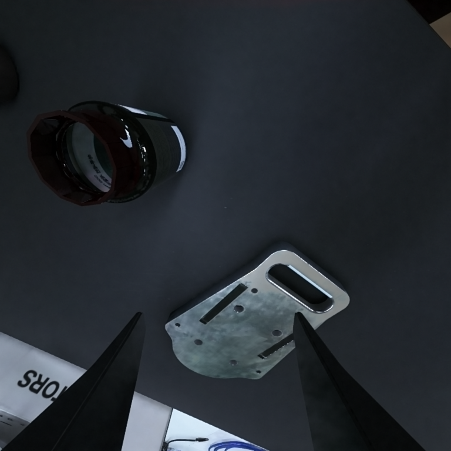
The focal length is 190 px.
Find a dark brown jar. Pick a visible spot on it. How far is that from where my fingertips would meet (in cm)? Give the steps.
Where the fingertips would meet: at (219, 321), depth ~ 9.7 cm
Dark brown jar: at (121, 152), depth ~ 10.7 cm
Forward = object depth - fingertip depth = 10.7 - 9.7 = 1.0 cm
Right of the fingertips ~ -5.4 cm
Down from the fingertips ~ -8.8 cm
Distance = sqrt(forward**2 + right**2 + down**2) = sqrt(1.0**2 + (-5.4)**2 + (-8.8)**2) = 10.4 cm
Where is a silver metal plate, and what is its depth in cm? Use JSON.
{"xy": [221, 347], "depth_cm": 30.5}
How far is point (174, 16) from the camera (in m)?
0.160
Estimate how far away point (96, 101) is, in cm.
11.2
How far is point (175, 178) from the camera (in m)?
0.217
